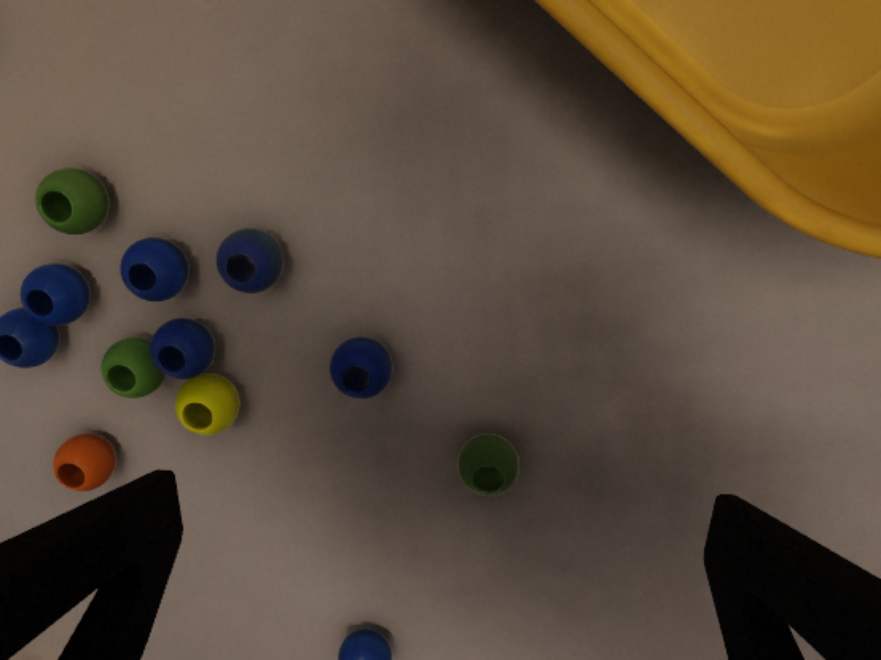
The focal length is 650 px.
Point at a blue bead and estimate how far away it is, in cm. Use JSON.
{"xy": [375, 365], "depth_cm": 18.9}
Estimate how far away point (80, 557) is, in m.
0.082
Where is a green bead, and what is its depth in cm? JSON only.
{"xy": [134, 380], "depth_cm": 20.5}
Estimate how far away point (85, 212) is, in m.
0.183
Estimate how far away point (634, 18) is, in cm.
16.5
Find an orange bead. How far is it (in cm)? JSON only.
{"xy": [74, 461], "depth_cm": 20.8}
